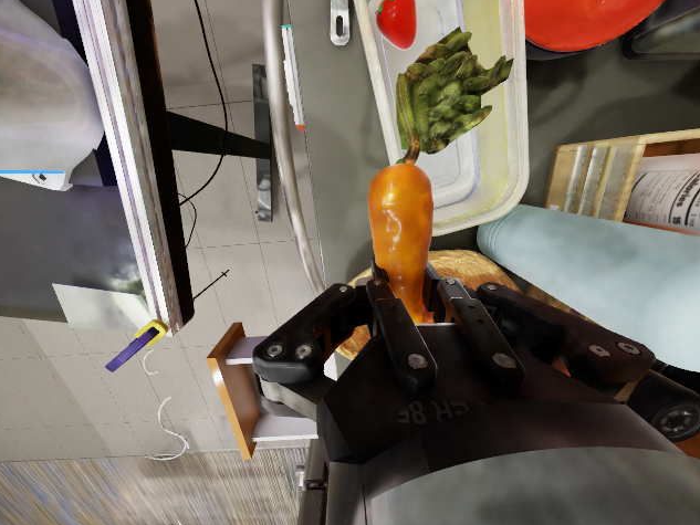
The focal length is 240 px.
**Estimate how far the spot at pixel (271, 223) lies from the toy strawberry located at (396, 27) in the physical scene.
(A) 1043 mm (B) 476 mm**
A

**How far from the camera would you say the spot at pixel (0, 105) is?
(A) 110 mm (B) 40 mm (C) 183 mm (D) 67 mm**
C

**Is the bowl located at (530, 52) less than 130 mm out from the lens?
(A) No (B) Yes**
A

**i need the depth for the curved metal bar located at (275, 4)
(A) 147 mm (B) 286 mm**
B

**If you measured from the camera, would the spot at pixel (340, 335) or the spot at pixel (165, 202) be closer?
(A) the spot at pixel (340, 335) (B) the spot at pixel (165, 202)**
A

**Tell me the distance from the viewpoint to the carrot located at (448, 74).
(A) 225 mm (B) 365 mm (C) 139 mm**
C

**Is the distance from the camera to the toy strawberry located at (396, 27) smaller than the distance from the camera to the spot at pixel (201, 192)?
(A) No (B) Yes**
B

